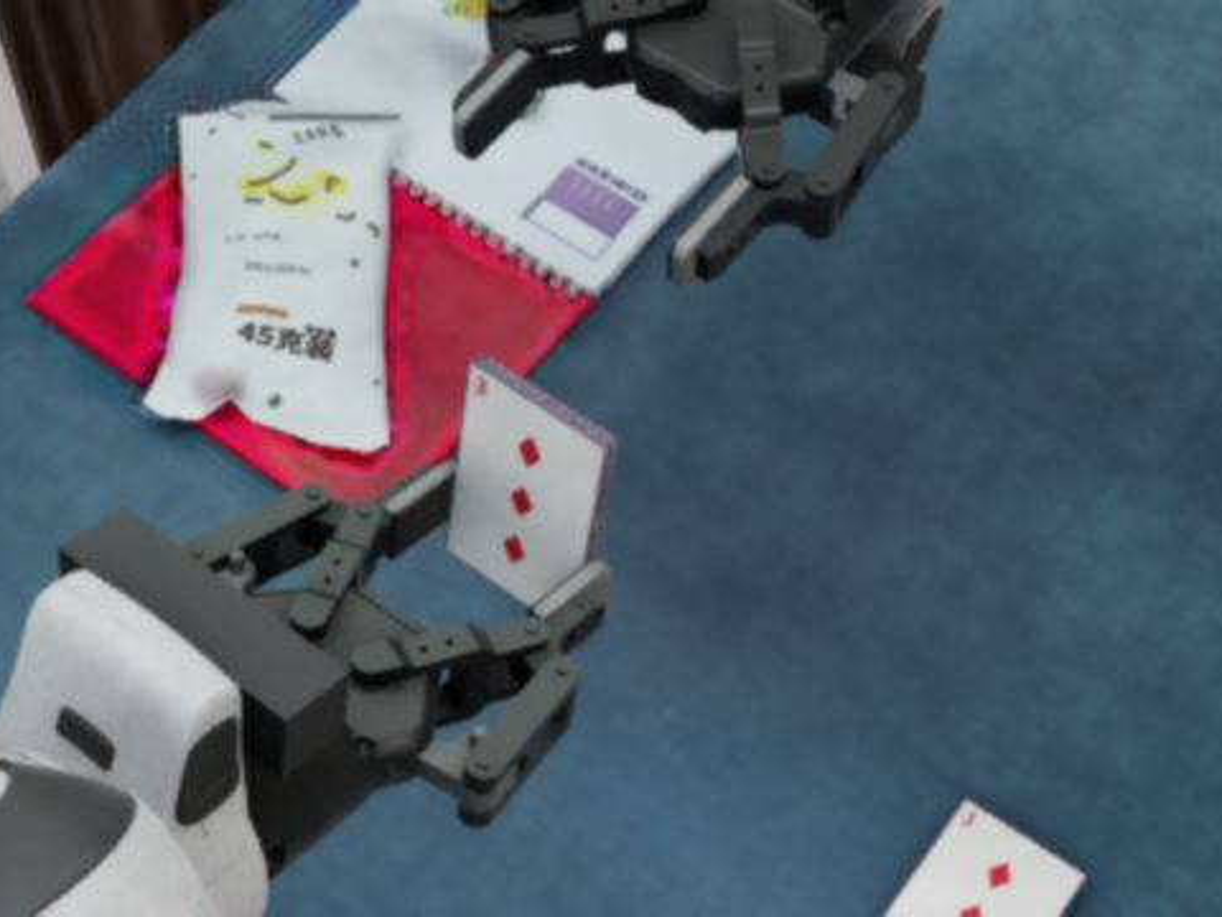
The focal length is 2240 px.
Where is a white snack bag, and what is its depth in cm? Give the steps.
Position in the image: (250, 253)
Edge pixels: (183, 262), (386, 283)
Size in pixels = √((386 − 183)² + (283 − 262)²) = 204 px
Real size ≈ 10.1 cm
Distance = focal length × real size / size in pixels = 2240 × 10.1 / 204 = 110.9 cm
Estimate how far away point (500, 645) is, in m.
0.718
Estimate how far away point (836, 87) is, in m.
0.769
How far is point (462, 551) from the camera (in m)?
0.794
